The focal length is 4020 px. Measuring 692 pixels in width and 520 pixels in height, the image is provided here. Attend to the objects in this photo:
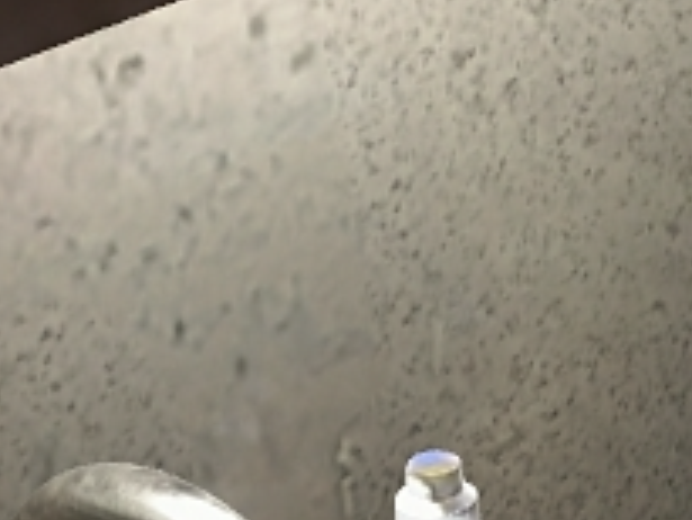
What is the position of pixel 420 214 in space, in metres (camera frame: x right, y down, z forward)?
(0.029, -0.018, 1.588)

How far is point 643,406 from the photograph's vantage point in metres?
1.706

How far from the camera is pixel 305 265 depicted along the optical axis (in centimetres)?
155.3

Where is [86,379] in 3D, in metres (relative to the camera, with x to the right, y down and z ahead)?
(-0.096, 0.044, 1.494)

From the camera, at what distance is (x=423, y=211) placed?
1589mm

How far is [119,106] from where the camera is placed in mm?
1471

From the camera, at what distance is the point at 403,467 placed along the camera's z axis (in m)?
1.618

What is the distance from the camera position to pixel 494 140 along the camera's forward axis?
1605mm

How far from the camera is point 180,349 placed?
1.521m

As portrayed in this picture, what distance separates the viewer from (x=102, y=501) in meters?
1.347

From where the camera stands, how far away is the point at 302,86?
1528 mm
